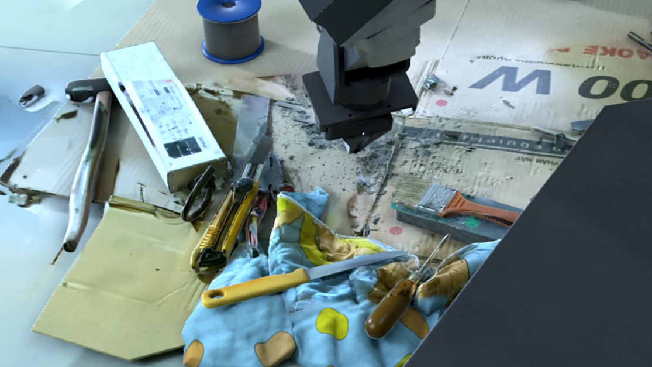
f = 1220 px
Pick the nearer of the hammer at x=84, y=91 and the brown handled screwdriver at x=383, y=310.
brown handled screwdriver
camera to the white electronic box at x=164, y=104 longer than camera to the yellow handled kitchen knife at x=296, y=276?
yes
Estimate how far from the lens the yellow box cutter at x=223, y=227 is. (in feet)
3.9
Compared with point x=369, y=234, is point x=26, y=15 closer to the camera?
no
